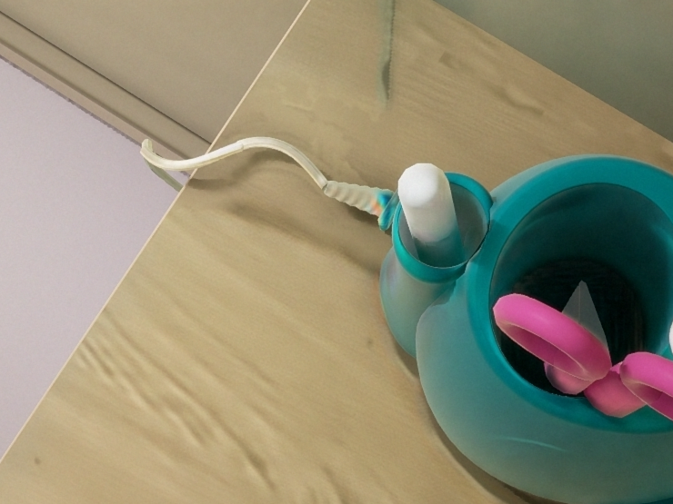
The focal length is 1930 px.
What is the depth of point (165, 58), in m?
1.057
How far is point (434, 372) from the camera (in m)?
0.539
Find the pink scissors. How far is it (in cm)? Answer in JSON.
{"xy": [577, 331], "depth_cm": 42.6}
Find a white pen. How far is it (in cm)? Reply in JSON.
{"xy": [427, 210], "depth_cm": 47.0}
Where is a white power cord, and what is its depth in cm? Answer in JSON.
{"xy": [373, 202], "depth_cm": 60.6}
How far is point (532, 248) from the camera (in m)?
0.558
